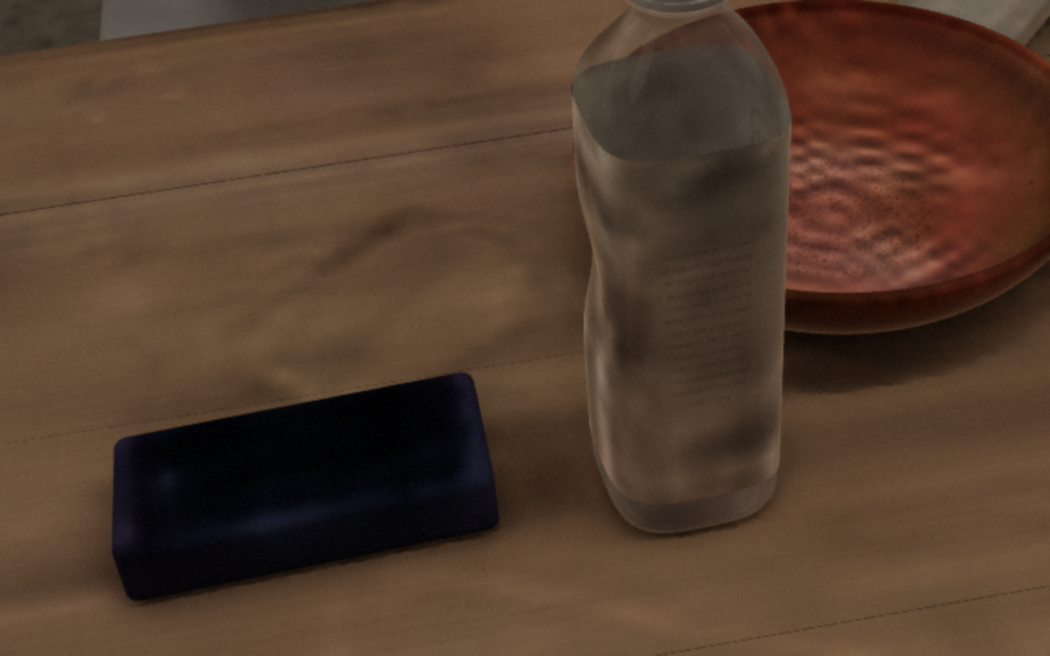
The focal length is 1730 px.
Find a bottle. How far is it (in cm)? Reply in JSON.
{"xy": [681, 463], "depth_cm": 58.0}
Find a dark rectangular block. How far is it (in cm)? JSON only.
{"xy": [345, 473], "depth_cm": 60.7}
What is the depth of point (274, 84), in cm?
86.0
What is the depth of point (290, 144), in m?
0.818
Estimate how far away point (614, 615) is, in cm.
58.3
